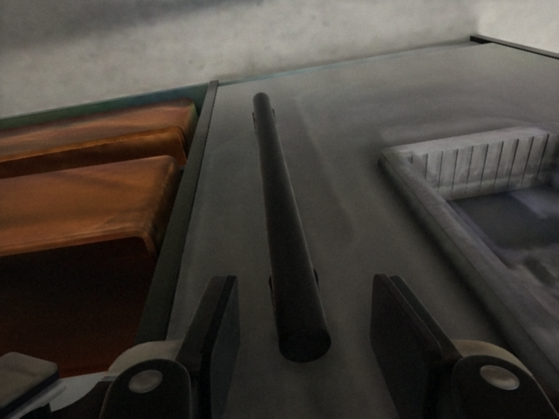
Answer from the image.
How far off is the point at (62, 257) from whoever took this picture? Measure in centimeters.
31.4 cm

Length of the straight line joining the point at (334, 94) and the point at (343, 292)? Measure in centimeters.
24.2 cm

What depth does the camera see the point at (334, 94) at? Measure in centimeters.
33.0 cm

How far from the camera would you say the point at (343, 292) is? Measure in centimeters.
13.2 cm

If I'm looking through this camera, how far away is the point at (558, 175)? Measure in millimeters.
201 mm

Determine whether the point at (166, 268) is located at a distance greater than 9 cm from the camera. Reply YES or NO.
YES

